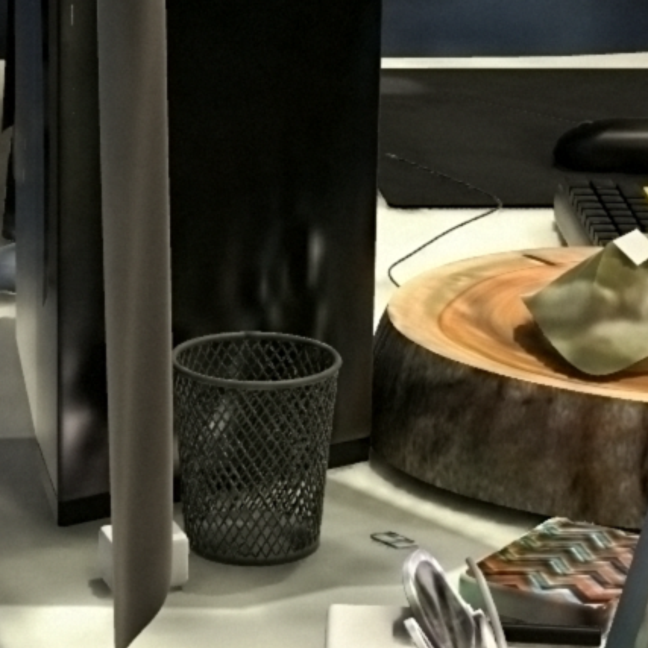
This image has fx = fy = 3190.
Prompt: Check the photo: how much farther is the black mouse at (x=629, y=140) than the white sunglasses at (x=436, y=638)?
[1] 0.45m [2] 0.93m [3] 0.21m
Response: [2]

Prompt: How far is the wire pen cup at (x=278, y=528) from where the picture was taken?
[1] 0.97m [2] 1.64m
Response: [2]

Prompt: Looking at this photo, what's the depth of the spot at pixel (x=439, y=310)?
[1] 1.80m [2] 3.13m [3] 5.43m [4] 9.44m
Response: [1]

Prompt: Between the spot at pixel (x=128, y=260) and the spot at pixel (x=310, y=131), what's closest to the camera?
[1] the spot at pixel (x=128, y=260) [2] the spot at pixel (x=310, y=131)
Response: [1]

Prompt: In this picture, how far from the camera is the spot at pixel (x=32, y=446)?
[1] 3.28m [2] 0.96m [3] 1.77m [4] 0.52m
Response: [3]

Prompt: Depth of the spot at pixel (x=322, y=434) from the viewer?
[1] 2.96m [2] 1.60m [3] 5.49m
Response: [2]

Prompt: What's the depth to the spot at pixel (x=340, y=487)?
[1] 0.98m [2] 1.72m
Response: [2]

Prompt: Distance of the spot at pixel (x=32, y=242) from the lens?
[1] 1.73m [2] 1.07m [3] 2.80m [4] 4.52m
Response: [1]

